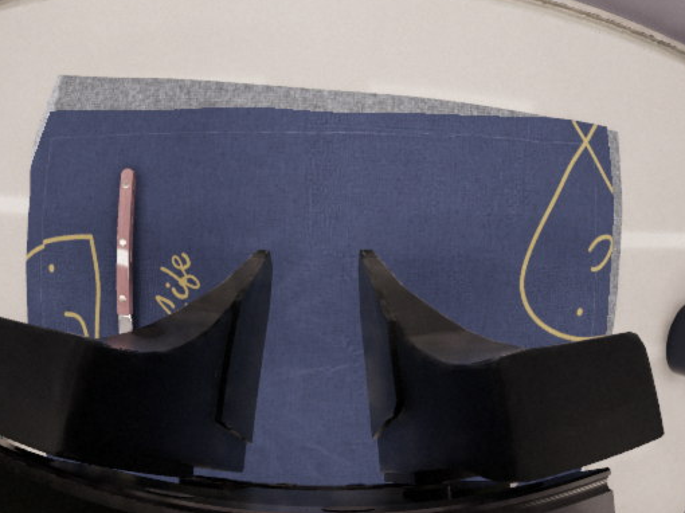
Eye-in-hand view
Query: Left of the end effector or right of it, where's the spot at pixel (227, 214)? Reply in plain English.
Result: In the photo, the spot at pixel (227, 214) is found to the left of the gripper.
Query: How far from the tips of my gripper is the spot at pixel (323, 316)? Roughly is fine. Reply in plain English.
Result: The separation between the fingertips and the spot at pixel (323, 316) measures 16 centimeters.
Query: How deep is the spot at pixel (227, 214) relative to the fingertips, in the gripper's pointing direction? Roughly is fine. Reply in plain English.
Result: Along where the gripper points, the separation between its tips and the spot at pixel (227, 214) is 10 centimeters.
